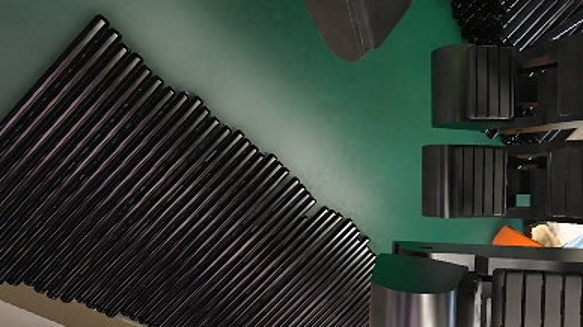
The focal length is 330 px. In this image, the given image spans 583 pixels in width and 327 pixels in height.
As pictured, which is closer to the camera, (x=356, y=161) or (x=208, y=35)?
(x=208, y=35)

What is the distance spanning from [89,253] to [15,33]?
0.14m

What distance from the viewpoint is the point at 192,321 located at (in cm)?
29.1

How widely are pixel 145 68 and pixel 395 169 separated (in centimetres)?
22.4

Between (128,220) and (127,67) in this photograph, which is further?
(128,220)

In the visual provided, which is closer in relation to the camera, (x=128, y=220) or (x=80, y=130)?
(x=80, y=130)

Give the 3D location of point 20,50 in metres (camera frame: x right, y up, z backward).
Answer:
(-0.150, 0.062, -0.216)

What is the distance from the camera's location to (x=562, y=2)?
0.797 feet

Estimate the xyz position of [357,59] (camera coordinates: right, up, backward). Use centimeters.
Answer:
(1.9, 2.7, -8.8)

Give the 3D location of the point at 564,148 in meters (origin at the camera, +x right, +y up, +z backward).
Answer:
(0.079, 0.004, -0.086)

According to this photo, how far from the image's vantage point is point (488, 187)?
9.2 cm

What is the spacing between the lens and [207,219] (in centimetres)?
26.9

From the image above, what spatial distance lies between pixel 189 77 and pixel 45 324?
1.08 metres

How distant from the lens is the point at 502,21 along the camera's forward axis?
24.2 centimetres

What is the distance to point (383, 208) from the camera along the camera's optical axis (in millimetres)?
328

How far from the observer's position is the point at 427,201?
0.10 m

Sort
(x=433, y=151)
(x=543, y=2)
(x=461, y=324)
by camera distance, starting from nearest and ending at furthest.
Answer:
(x=461, y=324) < (x=433, y=151) < (x=543, y=2)

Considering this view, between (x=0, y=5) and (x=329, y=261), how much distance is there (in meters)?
0.29

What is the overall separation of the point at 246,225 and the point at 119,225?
90 millimetres

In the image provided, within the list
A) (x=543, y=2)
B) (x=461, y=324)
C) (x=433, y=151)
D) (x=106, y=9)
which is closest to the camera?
(x=461, y=324)

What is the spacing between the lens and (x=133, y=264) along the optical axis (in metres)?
0.26

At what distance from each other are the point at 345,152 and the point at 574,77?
0.21m

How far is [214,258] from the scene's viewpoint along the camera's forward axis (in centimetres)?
28.1
